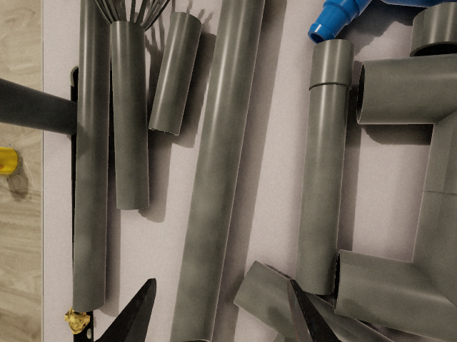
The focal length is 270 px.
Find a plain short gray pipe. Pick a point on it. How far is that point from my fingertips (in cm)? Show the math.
Where the fingertips would meet: pixel (221, 281), depth ~ 10.1 cm
Plain short gray pipe: pixel (161, 110), depth ~ 17.4 cm
Ahead = object depth - fingertip depth = 17.4 - 10.1 = 7.3 cm
Right of the fingertips ~ -4.1 cm
Down from the fingertips ~ -8.2 cm
Distance = sqrt(ahead**2 + right**2 + down**2) = sqrt(7.3**2 + (-4.1)**2 + (-8.2)**2) = 11.7 cm
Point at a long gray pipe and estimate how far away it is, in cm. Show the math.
Pixel: (224, 127)
Edge pixels: (196, 167), (237, 174)
Span in the image = sqrt((237 - 196)**2 + (174 - 167)**2) = 42 px
True span ~ 2.5 cm
Depth = focal length * true span / span in the image = 270 * 2.5 / 42 = 16.1 cm
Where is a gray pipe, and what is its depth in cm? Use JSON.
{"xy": [88, 231], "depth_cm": 19.3}
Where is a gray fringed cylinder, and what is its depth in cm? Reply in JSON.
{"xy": [134, 65], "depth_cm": 17.5}
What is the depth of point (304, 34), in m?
0.166
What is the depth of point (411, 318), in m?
0.115
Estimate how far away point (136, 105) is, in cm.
17.8
